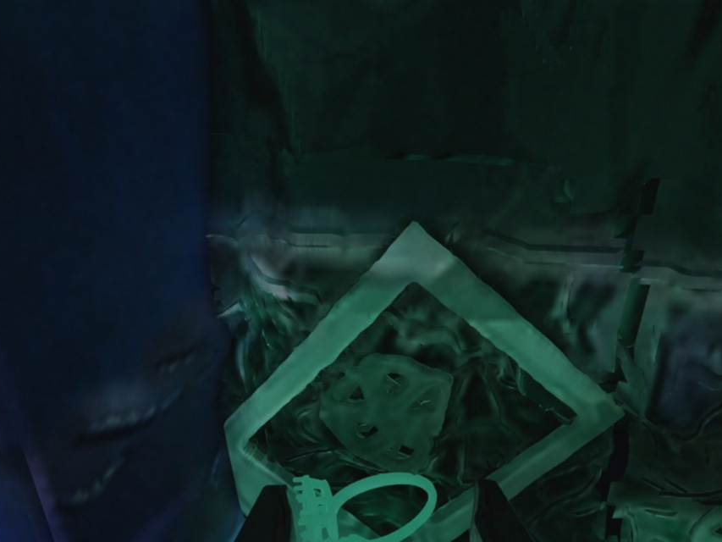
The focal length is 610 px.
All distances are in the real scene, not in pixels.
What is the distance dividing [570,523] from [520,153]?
7.2cm

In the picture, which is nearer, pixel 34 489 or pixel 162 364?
pixel 34 489

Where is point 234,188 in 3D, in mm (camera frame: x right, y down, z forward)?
(-21, -14, 100)

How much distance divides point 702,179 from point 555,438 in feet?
0.158

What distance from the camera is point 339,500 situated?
0.356ft

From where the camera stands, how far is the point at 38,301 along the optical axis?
7.0 centimetres

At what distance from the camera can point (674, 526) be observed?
0.108 m

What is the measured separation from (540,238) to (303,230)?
37 millimetres

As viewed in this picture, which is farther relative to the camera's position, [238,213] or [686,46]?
[238,213]

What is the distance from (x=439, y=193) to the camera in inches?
3.73

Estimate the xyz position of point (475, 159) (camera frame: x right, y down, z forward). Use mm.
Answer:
(17, -17, 93)

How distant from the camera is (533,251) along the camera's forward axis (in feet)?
0.302

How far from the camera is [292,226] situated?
0.098 m

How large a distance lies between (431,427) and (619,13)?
0.227 ft

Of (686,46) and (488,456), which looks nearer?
(686,46)

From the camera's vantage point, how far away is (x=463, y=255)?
0.313ft

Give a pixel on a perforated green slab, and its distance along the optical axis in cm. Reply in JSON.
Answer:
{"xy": [377, 384], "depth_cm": 10.2}

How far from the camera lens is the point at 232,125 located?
0.326ft
